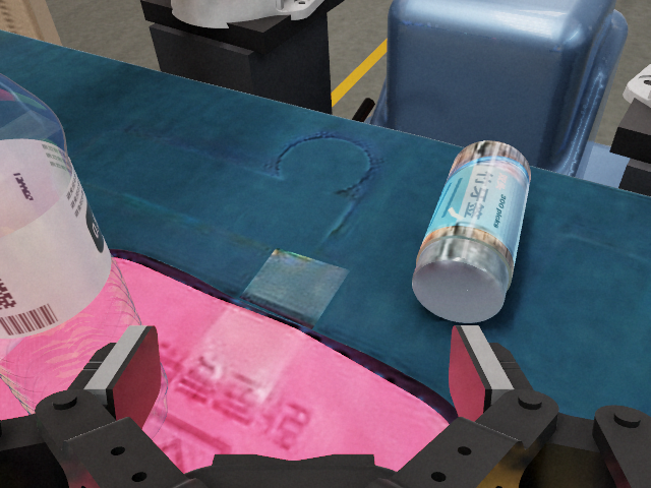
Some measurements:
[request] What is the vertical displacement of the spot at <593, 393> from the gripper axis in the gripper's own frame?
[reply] Down: 0.083 metres.
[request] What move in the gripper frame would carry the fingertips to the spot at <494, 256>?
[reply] Right: 0.095 metres, down: 0.019 metres, forward: 0.137 metres.
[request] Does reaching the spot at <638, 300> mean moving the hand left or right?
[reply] Right.
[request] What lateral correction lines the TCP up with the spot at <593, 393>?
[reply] Right: 0.144 metres.
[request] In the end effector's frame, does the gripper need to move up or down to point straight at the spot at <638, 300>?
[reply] Down.
